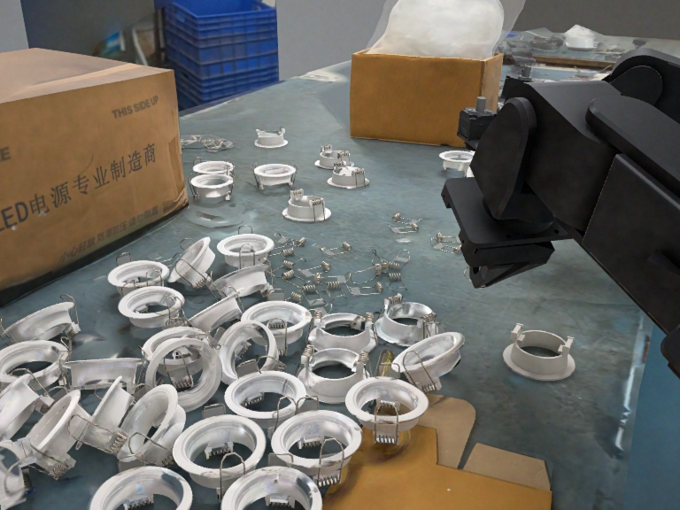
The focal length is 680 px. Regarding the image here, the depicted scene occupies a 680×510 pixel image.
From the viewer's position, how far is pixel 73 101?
70.3cm

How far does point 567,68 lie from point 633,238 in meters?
1.82

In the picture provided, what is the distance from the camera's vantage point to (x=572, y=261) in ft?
2.60

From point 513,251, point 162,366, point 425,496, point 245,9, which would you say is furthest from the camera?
point 245,9

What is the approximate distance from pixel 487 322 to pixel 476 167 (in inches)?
8.42

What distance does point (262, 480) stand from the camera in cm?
43.3

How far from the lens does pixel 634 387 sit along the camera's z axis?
0.57 metres

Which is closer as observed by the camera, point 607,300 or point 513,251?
point 513,251

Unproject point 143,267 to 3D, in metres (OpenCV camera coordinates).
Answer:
(-0.206, 0.014, 0.716)

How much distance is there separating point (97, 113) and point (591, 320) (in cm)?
55.7

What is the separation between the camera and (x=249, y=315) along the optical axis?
61.7cm

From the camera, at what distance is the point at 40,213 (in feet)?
2.26

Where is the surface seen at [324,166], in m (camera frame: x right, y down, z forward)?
(-0.025, -0.143, 1.107)

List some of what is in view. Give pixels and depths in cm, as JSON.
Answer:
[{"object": "white round plastic housing", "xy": [515, 359], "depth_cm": 59.1}]

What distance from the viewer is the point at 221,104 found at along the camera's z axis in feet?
5.06

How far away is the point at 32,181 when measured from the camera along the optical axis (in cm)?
67.3

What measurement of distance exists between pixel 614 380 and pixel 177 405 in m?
0.36

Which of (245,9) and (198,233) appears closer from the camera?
(198,233)
